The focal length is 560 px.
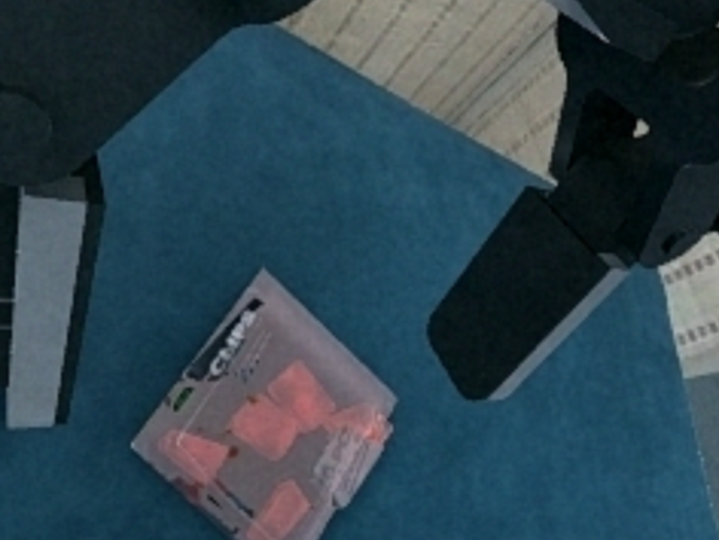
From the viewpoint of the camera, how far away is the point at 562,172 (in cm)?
10.3

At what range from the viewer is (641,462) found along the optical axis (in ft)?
1.529

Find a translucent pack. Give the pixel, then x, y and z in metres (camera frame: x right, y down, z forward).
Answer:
(287, 453), at (-0.038, 0.096, 0.277)

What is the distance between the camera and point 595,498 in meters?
0.415

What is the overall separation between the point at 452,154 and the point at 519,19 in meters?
0.344

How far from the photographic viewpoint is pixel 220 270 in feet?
1.071

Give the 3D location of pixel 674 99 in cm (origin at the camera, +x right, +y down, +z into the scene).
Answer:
(3.8, -2.0, 7.6)

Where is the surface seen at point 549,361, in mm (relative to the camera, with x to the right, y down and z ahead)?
(148, 79, 460)

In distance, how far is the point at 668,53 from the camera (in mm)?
79

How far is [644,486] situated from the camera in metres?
0.454

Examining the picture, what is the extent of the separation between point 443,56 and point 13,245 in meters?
0.761

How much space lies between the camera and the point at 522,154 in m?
0.846

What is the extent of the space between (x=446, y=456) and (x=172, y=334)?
18.8cm

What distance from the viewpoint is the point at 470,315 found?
0.371 feet

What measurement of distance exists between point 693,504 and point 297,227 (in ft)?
1.322

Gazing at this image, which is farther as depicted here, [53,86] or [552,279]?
[552,279]
